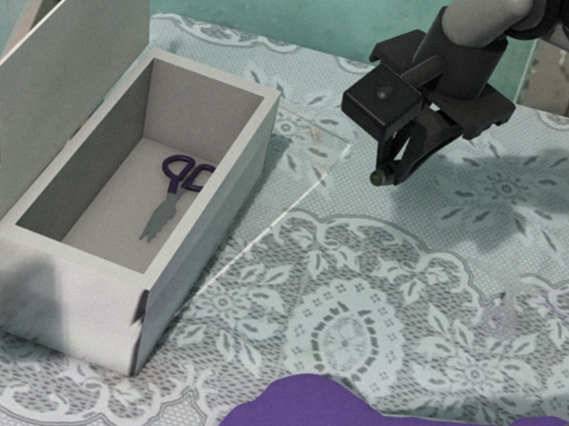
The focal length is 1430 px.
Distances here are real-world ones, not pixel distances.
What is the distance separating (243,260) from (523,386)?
25.4 centimetres

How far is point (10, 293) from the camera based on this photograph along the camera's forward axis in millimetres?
1064

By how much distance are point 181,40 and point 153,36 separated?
2.8cm

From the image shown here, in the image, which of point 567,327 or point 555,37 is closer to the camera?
point 555,37

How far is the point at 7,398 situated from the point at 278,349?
219mm

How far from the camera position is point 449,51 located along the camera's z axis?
3.378ft

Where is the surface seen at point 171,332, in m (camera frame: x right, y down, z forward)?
(-0.089, 0.095, 1.125)

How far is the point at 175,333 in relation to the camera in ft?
3.69

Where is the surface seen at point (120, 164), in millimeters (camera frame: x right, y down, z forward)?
(-144, -43, 1258)

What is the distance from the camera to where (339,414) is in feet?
3.54

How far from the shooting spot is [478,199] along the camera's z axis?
1.32 meters

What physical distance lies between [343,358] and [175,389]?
143mm

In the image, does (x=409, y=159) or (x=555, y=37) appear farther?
(x=409, y=159)

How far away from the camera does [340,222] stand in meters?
1.26

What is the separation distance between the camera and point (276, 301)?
117.3 cm

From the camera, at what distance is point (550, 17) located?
97.6 cm

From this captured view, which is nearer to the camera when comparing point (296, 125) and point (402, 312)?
point (402, 312)
